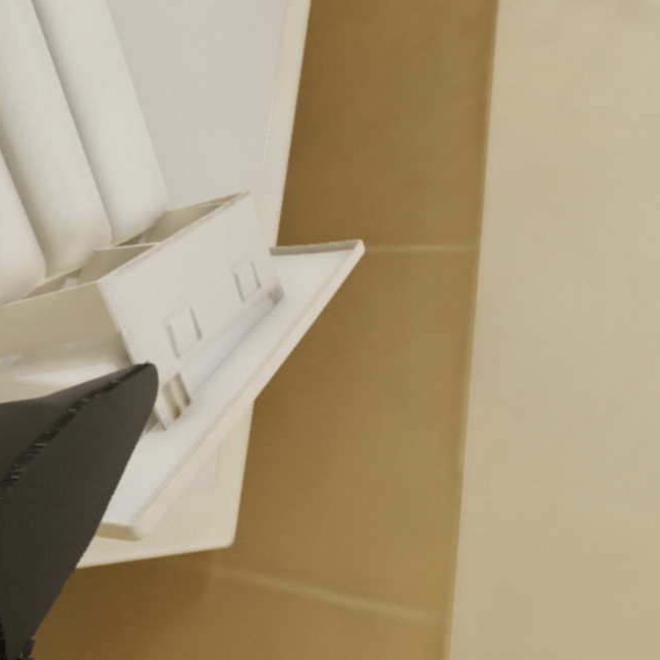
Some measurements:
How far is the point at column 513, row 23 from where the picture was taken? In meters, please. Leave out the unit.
0.595
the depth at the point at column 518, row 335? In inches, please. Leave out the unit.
20.7
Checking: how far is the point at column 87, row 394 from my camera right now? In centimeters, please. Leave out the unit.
9.8
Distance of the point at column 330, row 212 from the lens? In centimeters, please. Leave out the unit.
62.7
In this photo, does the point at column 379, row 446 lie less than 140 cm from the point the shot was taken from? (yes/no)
yes
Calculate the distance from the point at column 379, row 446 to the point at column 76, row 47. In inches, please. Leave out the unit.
15.6
